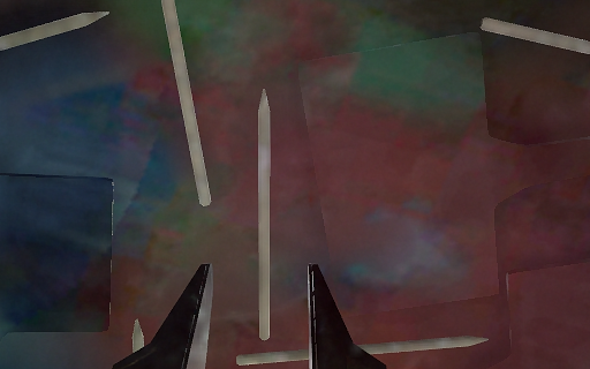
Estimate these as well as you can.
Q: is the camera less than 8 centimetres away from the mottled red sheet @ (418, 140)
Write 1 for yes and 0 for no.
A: 0
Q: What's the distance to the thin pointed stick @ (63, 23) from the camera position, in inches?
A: Roughly 5.2 inches.
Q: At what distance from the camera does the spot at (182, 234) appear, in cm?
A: Roughly 15.8 centimetres.
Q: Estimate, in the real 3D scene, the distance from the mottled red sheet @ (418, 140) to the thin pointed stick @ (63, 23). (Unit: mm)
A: Roughly 77 millimetres.
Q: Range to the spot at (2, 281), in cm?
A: Roughly 14.9 centimetres.
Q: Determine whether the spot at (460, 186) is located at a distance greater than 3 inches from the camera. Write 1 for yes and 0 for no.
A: 1
